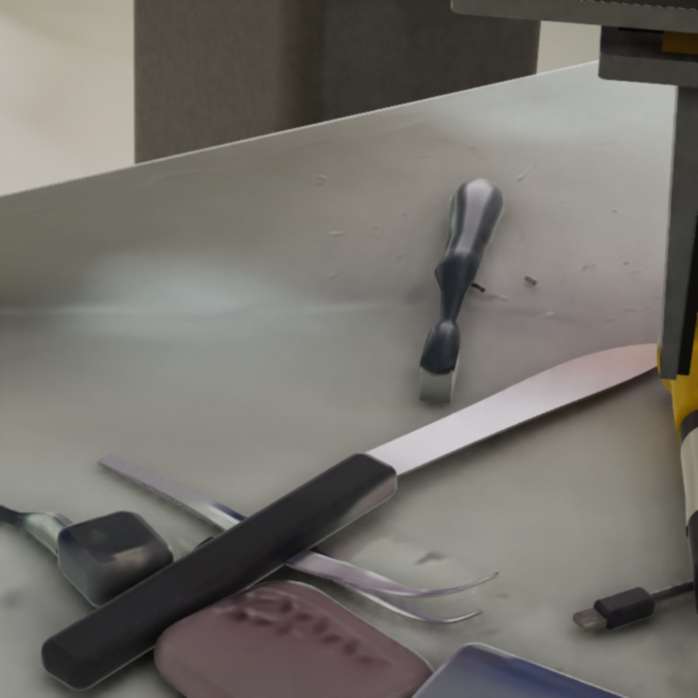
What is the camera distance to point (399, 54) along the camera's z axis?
109.5cm

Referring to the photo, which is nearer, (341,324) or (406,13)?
(341,324)

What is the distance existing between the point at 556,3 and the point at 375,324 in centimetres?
20.1

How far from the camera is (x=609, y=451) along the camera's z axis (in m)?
0.659

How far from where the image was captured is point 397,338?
708 mm

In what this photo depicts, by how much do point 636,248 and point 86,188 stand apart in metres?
0.180

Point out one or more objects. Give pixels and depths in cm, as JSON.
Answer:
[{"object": "black usb cable", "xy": [636, 603], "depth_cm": 58.9}, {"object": "tweezers", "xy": [384, 593], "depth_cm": 58.2}, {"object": "dark slender utensil", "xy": [470, 223], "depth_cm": 73.7}]

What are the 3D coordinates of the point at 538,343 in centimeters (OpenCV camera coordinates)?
(5.6, -0.2, 70.9)

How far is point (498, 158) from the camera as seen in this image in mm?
817

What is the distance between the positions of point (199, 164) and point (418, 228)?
0.083 m

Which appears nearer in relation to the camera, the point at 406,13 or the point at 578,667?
the point at 578,667

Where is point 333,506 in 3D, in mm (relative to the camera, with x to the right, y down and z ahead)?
(-4, 40, 609)

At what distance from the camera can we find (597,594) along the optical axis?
601 millimetres

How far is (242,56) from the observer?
1097mm

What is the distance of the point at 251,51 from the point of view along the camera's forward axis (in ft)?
3.575

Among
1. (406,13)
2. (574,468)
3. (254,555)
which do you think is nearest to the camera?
(254,555)

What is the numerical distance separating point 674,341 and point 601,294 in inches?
6.10

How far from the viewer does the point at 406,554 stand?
61.3 cm
